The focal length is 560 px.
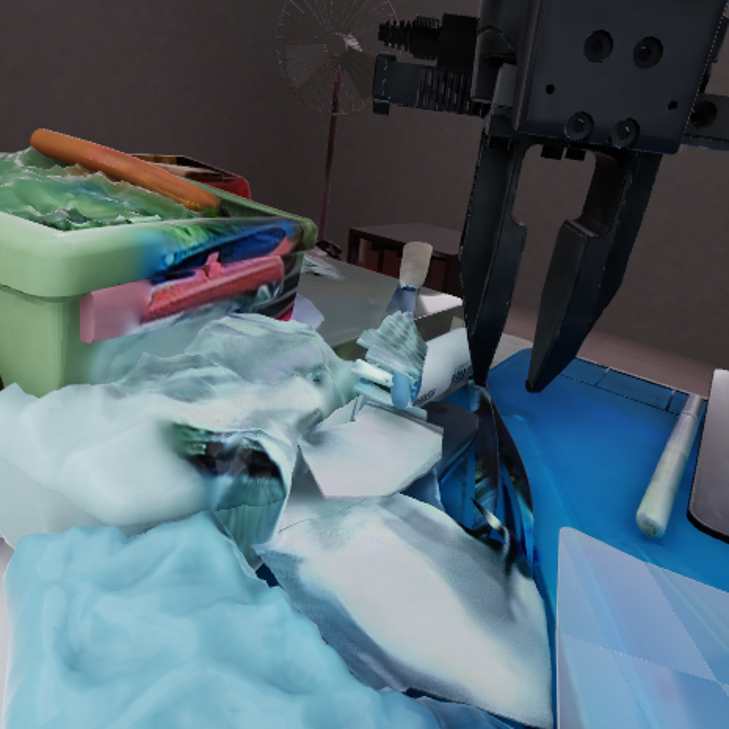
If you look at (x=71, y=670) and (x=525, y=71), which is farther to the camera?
(x=525, y=71)

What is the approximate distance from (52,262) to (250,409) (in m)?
0.043

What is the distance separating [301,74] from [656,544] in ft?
6.143

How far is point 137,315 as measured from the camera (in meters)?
0.105

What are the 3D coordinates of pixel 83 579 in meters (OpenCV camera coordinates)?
(-0.039, 0.030, 0.078)

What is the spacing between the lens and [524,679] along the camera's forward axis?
0.091 meters

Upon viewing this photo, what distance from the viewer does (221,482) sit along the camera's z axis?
0.310 feet

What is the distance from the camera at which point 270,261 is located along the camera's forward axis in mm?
145

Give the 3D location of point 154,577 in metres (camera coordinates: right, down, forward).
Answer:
(-0.029, 0.030, 0.079)

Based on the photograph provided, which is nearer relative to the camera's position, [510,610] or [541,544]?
[510,610]

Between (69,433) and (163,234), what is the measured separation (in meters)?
0.041

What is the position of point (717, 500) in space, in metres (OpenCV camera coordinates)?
(0.100, 0.039, 0.157)

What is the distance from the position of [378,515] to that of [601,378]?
15.9cm

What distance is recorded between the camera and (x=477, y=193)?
15.1cm

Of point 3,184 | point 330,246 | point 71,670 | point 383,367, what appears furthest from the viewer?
point 330,246

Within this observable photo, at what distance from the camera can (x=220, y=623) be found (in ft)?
0.250

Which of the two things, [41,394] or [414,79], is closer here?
[41,394]

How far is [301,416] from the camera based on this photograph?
119 millimetres

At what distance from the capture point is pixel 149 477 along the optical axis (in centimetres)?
9.1

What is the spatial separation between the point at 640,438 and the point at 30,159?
0.699ft

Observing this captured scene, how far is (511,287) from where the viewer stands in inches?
6.05

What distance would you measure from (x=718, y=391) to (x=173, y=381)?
9.08 inches

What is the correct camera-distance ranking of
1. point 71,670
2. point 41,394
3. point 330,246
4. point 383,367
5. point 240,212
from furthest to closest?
1. point 330,246
2. point 240,212
3. point 383,367
4. point 41,394
5. point 71,670
